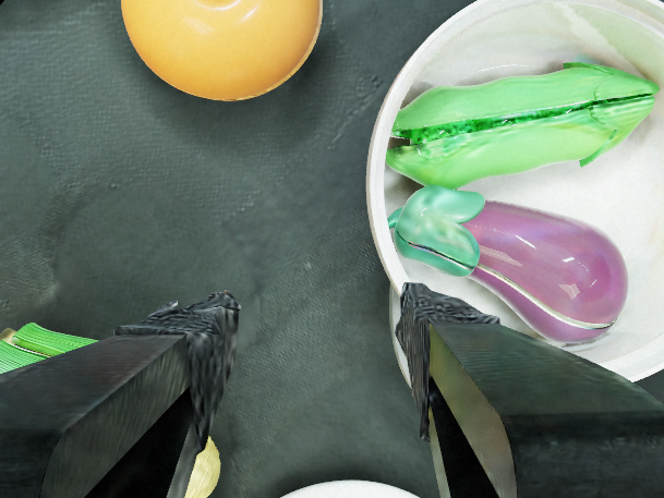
Would a 0.09 m advance of the TCP along its approach vector fall short of the purple eggplant seen at (562, 270)? Return a boolean.
Answer: false
Which side of the fingers is the toy orange seen at (192, 15) on, and how far over?
Answer: 0.038 m to the left
Measured only along the gripper's pointing direction, how far away from the fingertips is the toy pea pod seen at (616, 87)?
Answer: 0.106 m
